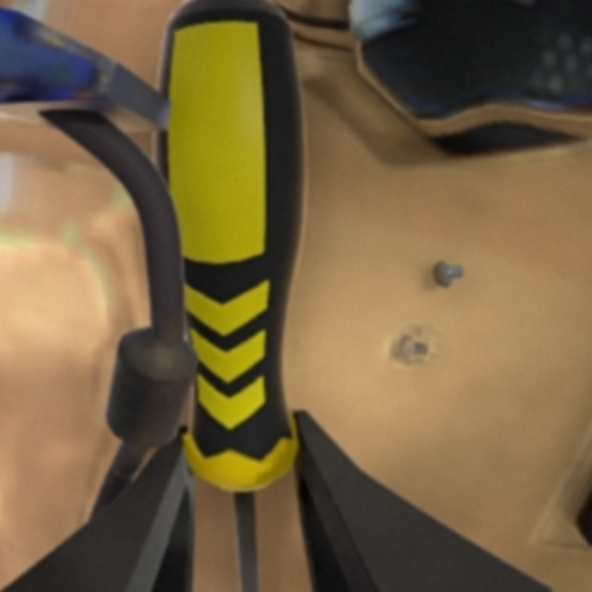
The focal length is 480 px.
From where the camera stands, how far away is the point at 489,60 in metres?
0.08

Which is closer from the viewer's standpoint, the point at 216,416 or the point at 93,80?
the point at 93,80

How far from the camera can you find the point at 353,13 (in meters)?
0.09

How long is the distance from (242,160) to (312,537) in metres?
0.08

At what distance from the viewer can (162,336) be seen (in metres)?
0.07

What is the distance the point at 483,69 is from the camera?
8.2 centimetres

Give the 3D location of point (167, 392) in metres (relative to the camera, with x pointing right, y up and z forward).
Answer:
(-0.020, -0.016, 0.075)

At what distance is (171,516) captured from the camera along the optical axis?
8.0 centimetres

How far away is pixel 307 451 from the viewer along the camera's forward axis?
8.9 centimetres

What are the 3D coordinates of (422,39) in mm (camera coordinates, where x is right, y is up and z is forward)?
(25, 50, 83)

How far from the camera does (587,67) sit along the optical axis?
2.89 inches

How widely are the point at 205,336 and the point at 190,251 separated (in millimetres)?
17

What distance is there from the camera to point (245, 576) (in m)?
0.11

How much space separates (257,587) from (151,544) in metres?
0.06

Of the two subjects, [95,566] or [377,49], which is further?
[377,49]

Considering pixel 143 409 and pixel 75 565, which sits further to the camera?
pixel 143 409

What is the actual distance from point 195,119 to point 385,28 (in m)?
0.04
